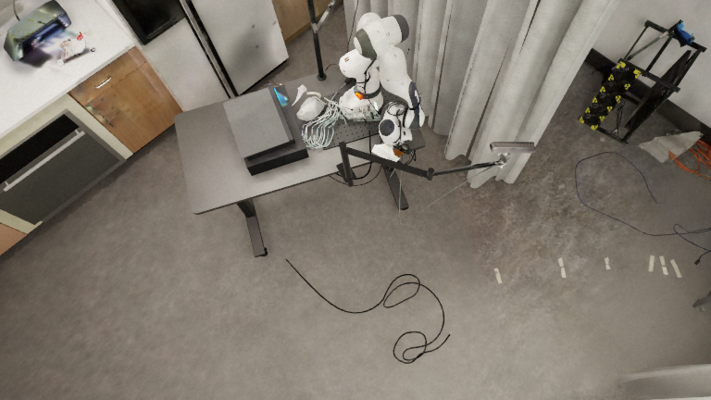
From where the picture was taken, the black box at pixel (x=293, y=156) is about 8 feet away.
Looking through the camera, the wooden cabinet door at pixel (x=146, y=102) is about 10 feet away.
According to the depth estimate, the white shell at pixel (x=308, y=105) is 8 feet from the camera.
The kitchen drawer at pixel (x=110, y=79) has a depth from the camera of 9 feet.
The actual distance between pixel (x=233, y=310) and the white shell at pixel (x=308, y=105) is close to 5 feet.
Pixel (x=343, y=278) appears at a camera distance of 10 feet.
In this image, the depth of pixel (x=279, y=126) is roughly 8 feet.
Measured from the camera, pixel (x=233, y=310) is 10 feet away.
